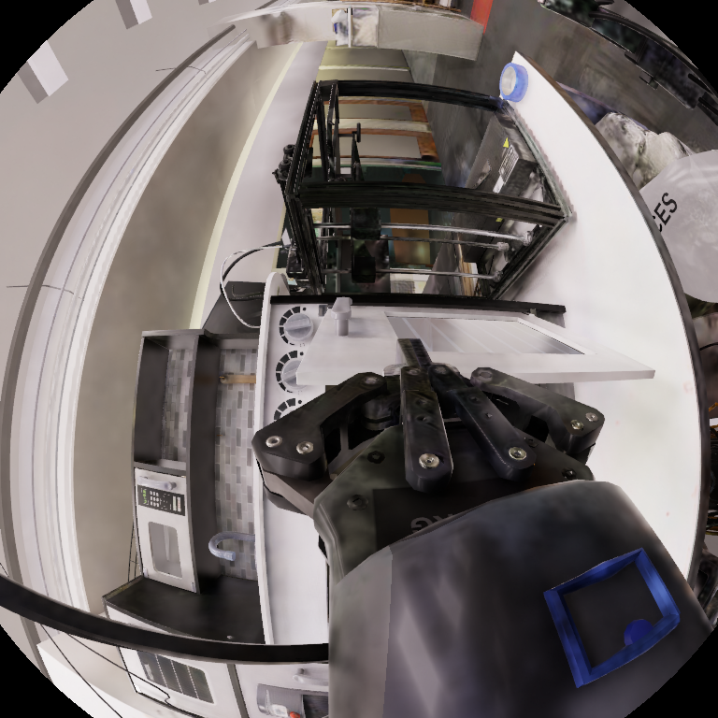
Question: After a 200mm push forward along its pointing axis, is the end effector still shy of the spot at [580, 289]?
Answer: Yes.

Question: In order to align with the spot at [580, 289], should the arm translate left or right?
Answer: right

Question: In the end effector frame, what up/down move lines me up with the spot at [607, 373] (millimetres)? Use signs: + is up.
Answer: -27

